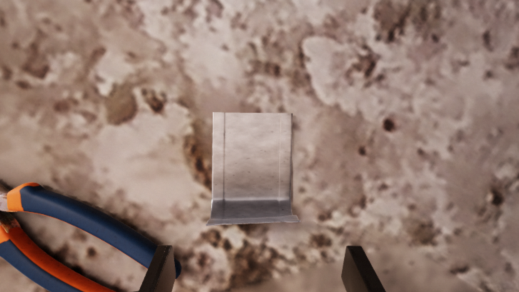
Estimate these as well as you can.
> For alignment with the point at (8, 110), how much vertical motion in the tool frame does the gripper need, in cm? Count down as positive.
-5.7
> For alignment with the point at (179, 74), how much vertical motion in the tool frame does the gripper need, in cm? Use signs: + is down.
-7.9
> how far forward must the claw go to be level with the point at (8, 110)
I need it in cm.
6.8
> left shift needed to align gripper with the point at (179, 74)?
Yes
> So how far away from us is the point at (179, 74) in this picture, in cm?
20.1
